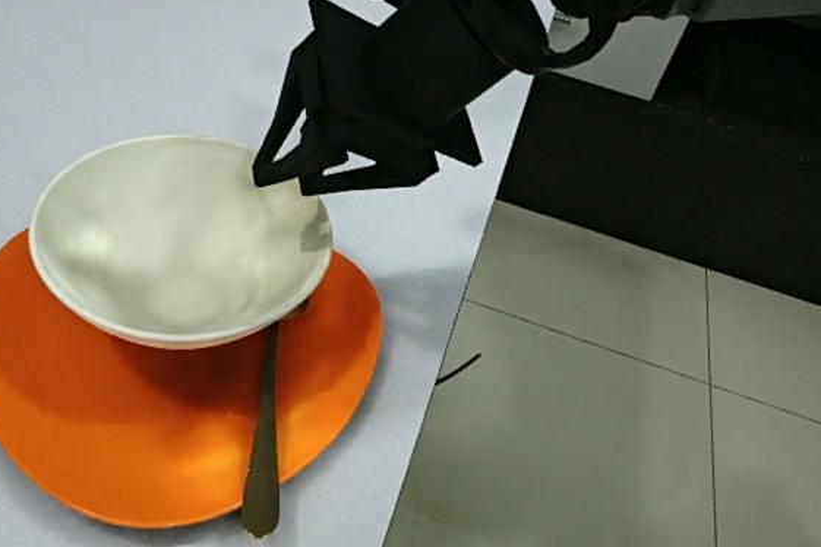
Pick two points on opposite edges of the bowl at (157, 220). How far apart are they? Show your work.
Actual size ≈ 16.8 cm
Opposite edges: (29, 242), (331, 242)
Apparent size = 331 - 29 = 302 px
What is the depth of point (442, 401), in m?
1.43
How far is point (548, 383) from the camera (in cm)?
150.6
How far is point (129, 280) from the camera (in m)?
0.49
